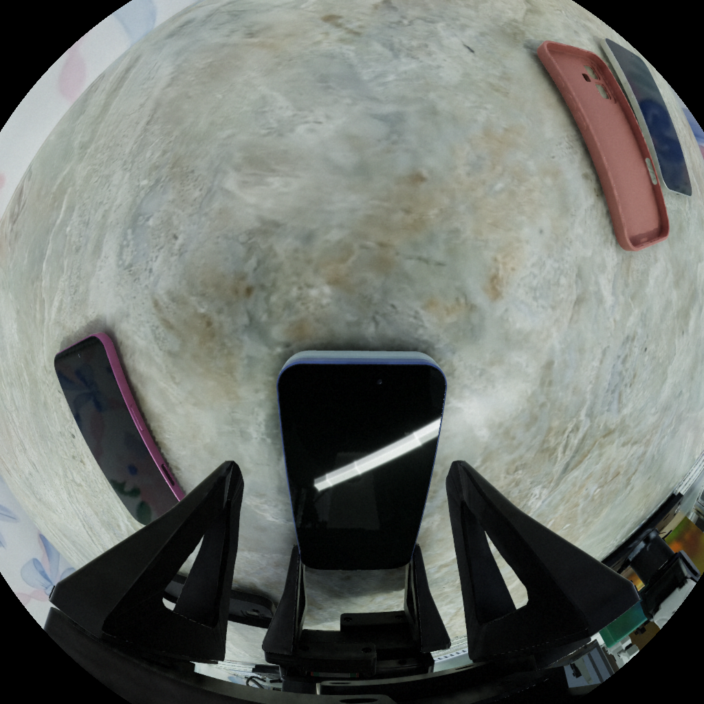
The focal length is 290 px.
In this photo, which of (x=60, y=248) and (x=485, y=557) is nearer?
(x=485, y=557)

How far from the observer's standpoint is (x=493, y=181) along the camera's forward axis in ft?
0.363

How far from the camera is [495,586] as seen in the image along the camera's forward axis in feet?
0.218

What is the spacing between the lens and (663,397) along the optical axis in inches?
5.68

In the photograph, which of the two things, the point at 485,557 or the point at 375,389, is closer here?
the point at 485,557

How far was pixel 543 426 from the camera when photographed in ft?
0.473

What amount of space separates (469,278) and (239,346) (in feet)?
0.372

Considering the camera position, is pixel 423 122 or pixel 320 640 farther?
pixel 320 640

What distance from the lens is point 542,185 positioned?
11.0 centimetres

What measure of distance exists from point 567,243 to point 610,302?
0.172ft

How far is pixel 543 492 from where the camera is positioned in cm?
15.9

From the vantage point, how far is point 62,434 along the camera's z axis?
5.82 inches

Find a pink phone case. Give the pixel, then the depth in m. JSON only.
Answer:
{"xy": [621, 179], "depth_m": 0.101}

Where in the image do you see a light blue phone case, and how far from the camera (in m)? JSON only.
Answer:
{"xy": [329, 353], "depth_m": 0.121}

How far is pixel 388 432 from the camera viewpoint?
122 mm

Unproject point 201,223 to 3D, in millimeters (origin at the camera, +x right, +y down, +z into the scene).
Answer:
(-73, -62, 115)

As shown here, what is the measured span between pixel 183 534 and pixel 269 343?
0.302 feet

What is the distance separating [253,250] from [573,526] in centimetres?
33.2

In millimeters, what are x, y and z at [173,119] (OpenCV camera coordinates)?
(-98, -127, 98)
